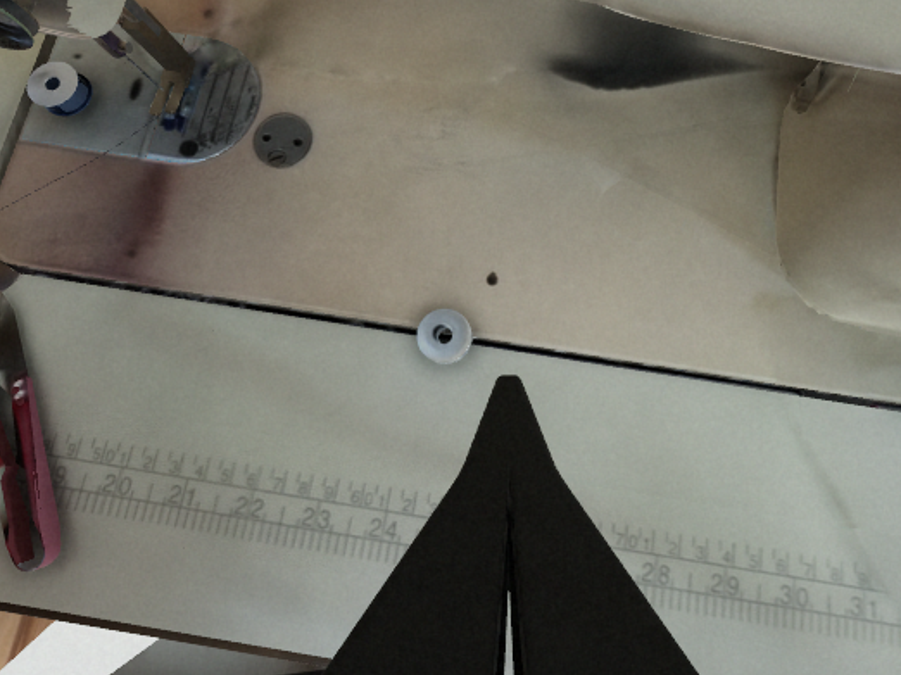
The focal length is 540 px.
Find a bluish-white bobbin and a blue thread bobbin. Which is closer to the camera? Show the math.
Bluish-white bobbin: at (442, 351), depth: about 20.7 cm
Blue thread bobbin: at (63, 83), depth: about 22.8 cm
Comparison: 20.7 < 22.8
Closer: bluish-white bobbin
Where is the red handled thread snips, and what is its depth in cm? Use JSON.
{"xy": [42, 494], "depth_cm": 19.6}
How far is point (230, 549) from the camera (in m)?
0.20
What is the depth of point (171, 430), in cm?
20.8
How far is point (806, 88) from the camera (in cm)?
20.2
